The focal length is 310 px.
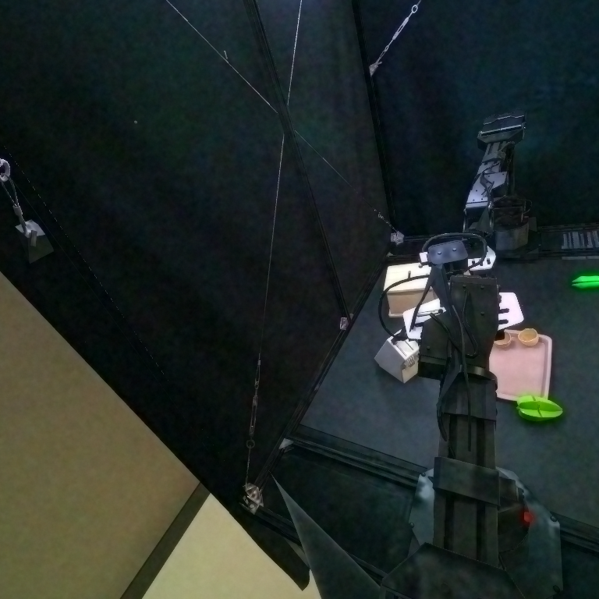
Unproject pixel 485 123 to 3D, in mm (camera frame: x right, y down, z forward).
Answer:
(505, -477, 854)

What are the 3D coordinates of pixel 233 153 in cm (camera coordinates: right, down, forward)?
(-13.2, -29.2, 63.0)

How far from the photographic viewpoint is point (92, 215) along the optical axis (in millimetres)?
424

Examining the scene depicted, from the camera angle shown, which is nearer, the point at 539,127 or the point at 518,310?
the point at 518,310

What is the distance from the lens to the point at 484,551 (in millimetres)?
215

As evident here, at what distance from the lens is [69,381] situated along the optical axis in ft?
3.478

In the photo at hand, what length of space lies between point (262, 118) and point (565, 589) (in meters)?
0.967

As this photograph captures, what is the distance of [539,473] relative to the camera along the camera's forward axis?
0.567m

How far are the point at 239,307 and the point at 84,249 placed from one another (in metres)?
0.299

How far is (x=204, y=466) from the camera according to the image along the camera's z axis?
59.7 centimetres

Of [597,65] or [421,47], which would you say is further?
[421,47]

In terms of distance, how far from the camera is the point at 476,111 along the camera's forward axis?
1.076 metres

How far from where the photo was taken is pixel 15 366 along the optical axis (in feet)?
3.090

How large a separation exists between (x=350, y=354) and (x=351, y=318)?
0.148 metres

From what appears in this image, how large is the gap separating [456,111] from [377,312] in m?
0.742

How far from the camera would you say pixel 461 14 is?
36.90 inches

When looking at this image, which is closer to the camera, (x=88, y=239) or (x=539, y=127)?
(x=88, y=239)
